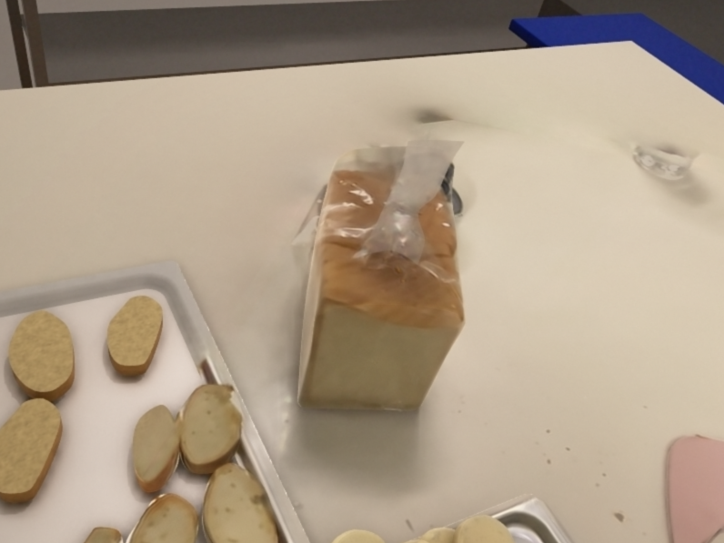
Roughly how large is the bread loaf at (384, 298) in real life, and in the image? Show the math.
True span ≈ 26.0 cm
Opposite edges: (378, 410), (394, 146)
Span in pixels = √((394 − 378)² + (410 − 146)²) = 264 px
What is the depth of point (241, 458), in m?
0.55
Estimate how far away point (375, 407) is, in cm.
60.4
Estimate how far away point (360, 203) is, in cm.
60.0
